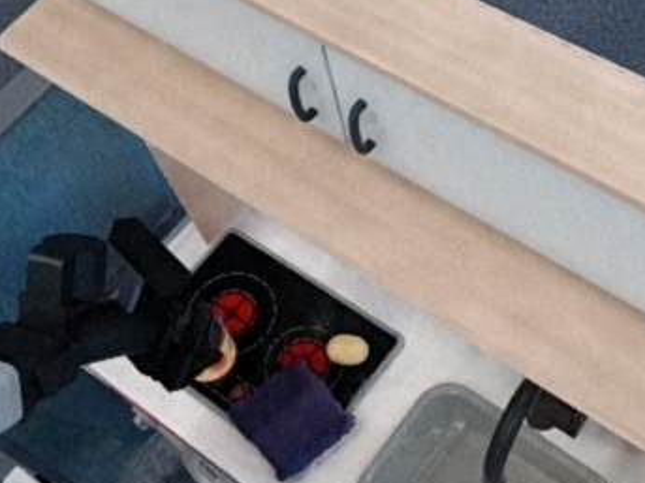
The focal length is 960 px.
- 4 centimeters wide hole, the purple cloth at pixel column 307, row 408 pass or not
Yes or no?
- no
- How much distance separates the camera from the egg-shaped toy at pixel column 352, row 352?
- ~104.0 centimeters
